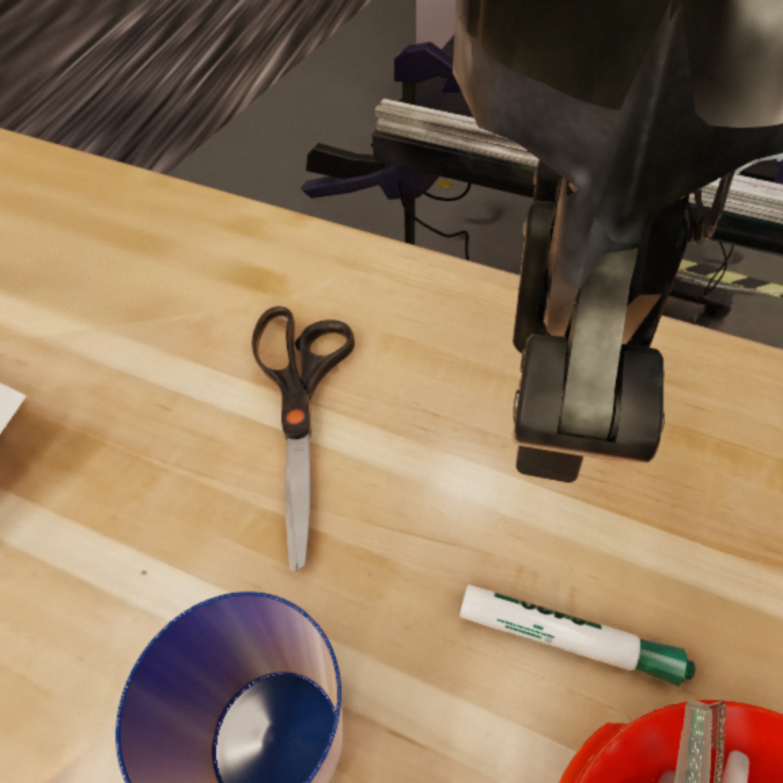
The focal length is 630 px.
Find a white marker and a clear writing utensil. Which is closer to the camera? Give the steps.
White marker: pixel (538, 625), depth ≈ 32.3 cm
Clear writing utensil: pixel (703, 732), depth ≈ 23.2 cm
Compare the depths: 23.2 < 32.3
Closer: clear writing utensil
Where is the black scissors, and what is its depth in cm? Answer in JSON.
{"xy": [291, 393], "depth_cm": 41.6}
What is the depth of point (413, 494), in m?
0.39
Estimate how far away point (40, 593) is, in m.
0.35
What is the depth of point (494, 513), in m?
0.38
